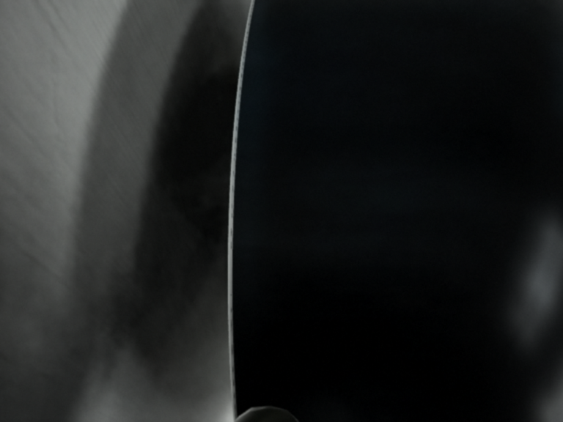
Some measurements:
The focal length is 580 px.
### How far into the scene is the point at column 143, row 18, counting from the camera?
0.181 meters.

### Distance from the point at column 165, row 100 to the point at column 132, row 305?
0.072 meters.

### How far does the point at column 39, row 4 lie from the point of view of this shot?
0.136 meters.

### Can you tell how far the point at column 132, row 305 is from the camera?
0.199 meters.

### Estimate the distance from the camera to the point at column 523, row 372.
0.134 meters.

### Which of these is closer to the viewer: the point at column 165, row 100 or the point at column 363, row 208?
The point at column 363, row 208.

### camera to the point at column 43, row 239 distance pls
0.149 meters.

